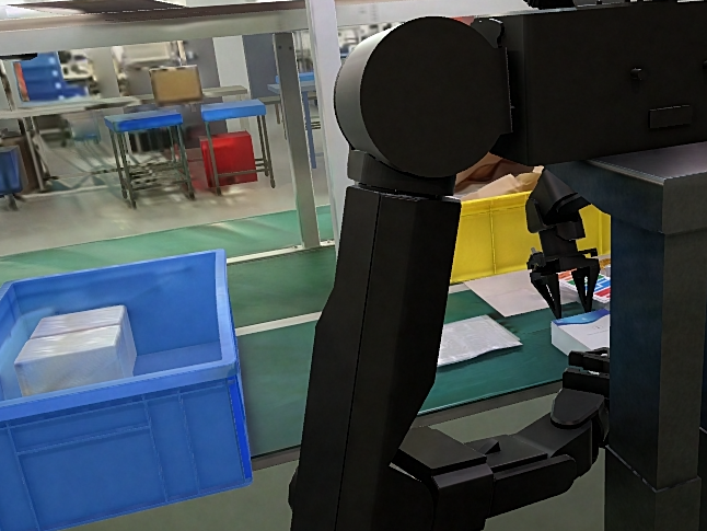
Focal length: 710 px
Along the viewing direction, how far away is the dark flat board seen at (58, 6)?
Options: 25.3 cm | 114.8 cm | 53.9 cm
114.8 cm
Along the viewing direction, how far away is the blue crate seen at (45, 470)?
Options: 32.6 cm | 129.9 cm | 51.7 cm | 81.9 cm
81.9 cm
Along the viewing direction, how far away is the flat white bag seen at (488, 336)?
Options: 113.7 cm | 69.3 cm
113.7 cm
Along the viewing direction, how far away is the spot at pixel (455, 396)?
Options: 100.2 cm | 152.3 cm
100.2 cm
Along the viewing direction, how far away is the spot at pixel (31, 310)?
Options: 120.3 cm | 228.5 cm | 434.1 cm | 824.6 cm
120.3 cm
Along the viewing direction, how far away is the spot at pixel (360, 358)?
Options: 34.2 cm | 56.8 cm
56.8 cm
